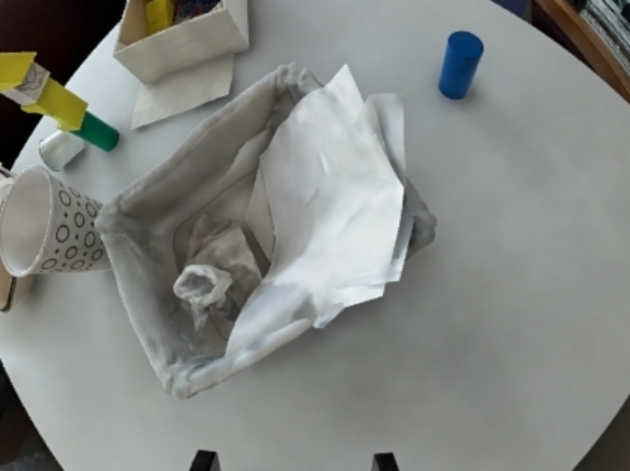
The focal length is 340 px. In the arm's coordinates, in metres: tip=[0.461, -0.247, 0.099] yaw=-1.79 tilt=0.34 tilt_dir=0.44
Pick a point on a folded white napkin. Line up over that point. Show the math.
Folded white napkin: at (351, 173)
Spot straight below the gripper: (338, 376)
Error right in the picture ≈ 0.018 m
Error up in the picture ≈ 0.127 m
Picture right, in the arm's axes = (cos(yaw), sin(yaw)) = (cos(-1.79), sin(-1.79)) = (-0.217, -0.976)
Picture up, in the arm's axes = (-sin(yaw), cos(yaw)) = (0.976, -0.217)
Move = error right × picture right + error up × picture up = 0.018 × (-0.217, -0.976) + 0.127 × (0.976, -0.217) = (0.120, -0.045) m
New position = tip + move = (0.461, -0.247) + (0.120, -0.045) = (0.581, -0.292) m
Distance to move = √(0.120² + (-0.045)²) = 0.128 m
Lined up already (within 0.02 m)? 0.128 ≥ 0.02, so no
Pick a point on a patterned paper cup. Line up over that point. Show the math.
Patterned paper cup: at (51, 238)
Spot straight below the gripper: (338, 376)
Error right in the picture ≈ -0.184 m
Error up in the picture ≈ 0.096 m
Picture right, in the arm's axes = (cos(yaw), sin(yaw)) = (cos(-1.79), sin(-1.79)) = (-0.217, -0.976)
Picture up, in the arm's axes = (-sin(yaw), cos(yaw)) = (0.976, -0.217)
Move = error right × picture right + error up × picture up = -0.184 × (-0.217, -0.976) + 0.096 × (0.976, -0.217) = (0.134, 0.159) m
New position = tip + move = (0.461, -0.247) + (0.134, 0.159) = (0.595, -0.088) m
Distance to move = √(0.134² + 0.159²) = 0.208 m
Lined up already (within 0.02 m)? 0.208 ≥ 0.02, so no
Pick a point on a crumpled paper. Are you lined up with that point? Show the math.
Crumpled paper: at (210, 274)
Spot straight below the gripper: (338, 376)
Error right in the picture ≈ -0.071 m
Error up in the picture ≈ 0.076 m
Picture right, in the arm's axes = (cos(yaw), sin(yaw)) = (cos(-1.79), sin(-1.79)) = (-0.217, -0.976)
Picture up, in the arm's axes = (-sin(yaw), cos(yaw)) = (0.976, -0.217)
Move = error right × picture right + error up × picture up = -0.071 × (-0.217, -0.976) + 0.076 × (0.976, -0.217) = (0.090, 0.053) m
New position = tip + move = (0.461, -0.247) + (0.090, 0.053) = (0.551, -0.194) m
Distance to move = √(0.090² + 0.053²) = 0.104 m
Lined up (within 0.02 m)? 0.104 ≥ 0.02, so no
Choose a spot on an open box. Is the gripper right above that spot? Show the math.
Open box: at (149, 59)
Spot straight below the gripper: (338, 376)
Error right in the picture ≈ -0.182 m
Error up in the picture ≈ 0.296 m
Picture right, in the arm's axes = (cos(yaw), sin(yaw)) = (cos(-1.79), sin(-1.79)) = (-0.217, -0.976)
Picture up, in the arm's axes = (-sin(yaw), cos(yaw)) = (0.976, -0.217)
Move = error right × picture right + error up × picture up = -0.182 × (-0.217, -0.976) + 0.296 × (0.976, -0.217) = (0.328, 0.113) m
New position = tip + move = (0.461, -0.247) + (0.328, 0.113) = (0.789, -0.134) m
Distance to move = √(0.328² + 0.113²) = 0.347 m
Lined up (within 0.02 m)? 0.347 ≥ 0.02, so no
